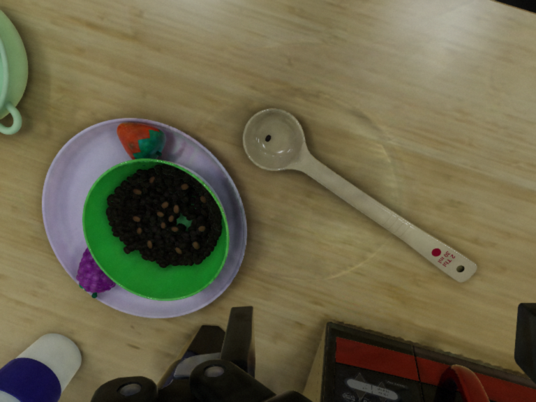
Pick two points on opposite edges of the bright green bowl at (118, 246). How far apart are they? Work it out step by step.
Real span ≈ 15.5 cm
Opposite edges: (83, 229), (228, 229)
Span in pixels = 228 − 83 = 145 px
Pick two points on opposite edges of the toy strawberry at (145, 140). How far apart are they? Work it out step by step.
Real span ≈ 4.8 cm
Opposite edges: (120, 140), (165, 140)
Span in pixels = 165 − 120 = 45 px
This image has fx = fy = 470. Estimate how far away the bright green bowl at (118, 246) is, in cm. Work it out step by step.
Depth = focal length × real span ÷ span in pixels = 470 × 15.5 ÷ 145 = 50.2 cm
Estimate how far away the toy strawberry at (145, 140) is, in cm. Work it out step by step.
Depth = focal length × real span ÷ span in pixels = 470 × 4.8 ÷ 45 = 50.1 cm
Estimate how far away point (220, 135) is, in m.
0.512
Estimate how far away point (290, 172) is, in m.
0.513
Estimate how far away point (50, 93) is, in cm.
52.6
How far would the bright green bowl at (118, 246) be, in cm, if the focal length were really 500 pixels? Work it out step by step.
Depth = focal length × real span ÷ span in pixels = 500 × 15.5 ÷ 145 = 53.4 cm
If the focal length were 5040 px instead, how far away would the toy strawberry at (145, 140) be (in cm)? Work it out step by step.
Depth = focal length × real span ÷ span in pixels = 5040 × 4.8 ÷ 45 = 537.6 cm
